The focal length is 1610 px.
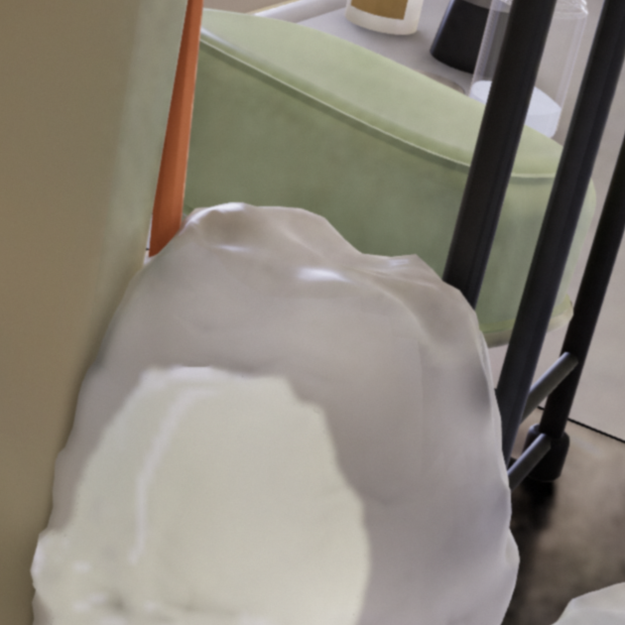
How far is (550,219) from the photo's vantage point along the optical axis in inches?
15.96

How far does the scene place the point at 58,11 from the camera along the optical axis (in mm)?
306

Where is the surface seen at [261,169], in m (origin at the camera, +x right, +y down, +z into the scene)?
(-0.013, -0.037, 0.418)

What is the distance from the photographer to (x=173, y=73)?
32.0cm

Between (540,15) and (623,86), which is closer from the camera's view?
(540,15)

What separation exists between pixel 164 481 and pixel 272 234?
55 millimetres

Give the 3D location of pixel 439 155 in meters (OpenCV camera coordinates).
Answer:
(0.032, -0.040, 0.409)

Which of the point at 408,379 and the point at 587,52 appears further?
the point at 587,52

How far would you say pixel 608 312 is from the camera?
68.7 centimetres

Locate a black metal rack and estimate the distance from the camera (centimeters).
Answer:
[562,381], 52.9 centimeters

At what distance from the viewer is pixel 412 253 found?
1.339 feet

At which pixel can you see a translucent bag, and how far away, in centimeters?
(389, 491), 30.7 centimeters

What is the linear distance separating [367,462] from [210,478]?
32mm

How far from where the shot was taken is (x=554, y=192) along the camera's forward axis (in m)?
0.403

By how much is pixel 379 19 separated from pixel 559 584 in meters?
0.601

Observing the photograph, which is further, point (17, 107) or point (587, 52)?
point (587, 52)

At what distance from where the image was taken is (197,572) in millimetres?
322

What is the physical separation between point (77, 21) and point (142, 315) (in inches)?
2.33

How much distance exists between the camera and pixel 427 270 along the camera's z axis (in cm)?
33.3
